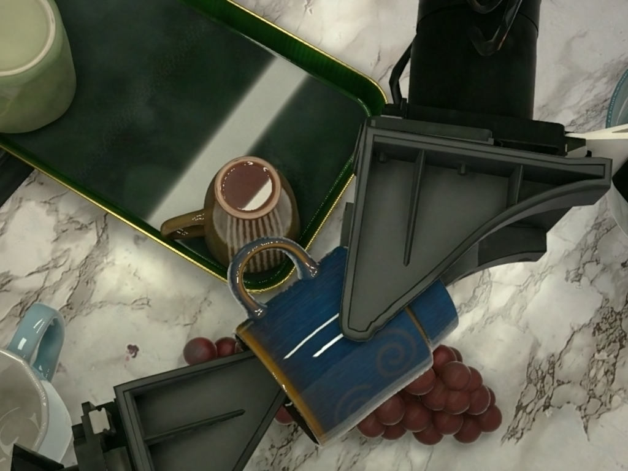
1. Okay, the brown mug at pixel (x=230, y=220) versus the dark blue mug at pixel (x=310, y=340): which one's closer to the camera?
1. the brown mug
2. the dark blue mug
2. the dark blue mug
2. Give the 3D distance separating the dark blue mug at pixel (x=310, y=340) and the point at (x=72, y=354).
1. 33 cm
2. 69 cm
1. 33 cm
3. Next, the distance between the point at (x=474, y=368) and the brown mug at pixel (x=230, y=220).
1. 19 cm
2. 10 cm
1. 19 cm
4. Give me the range from the camera to the point at (x=215, y=81).
1. 36 cm
2. 75 cm
3. 156 cm
2. 75 cm
5. what depth is the point at (x=220, y=408) at
1. 79 cm
2. 146 cm
3. 271 cm
4. 43 cm
4. 43 cm
6. distance from the point at (x=220, y=408) to the point at (x=354, y=5)?
1. 26 cm
2. 43 cm
3. 73 cm
2. 43 cm
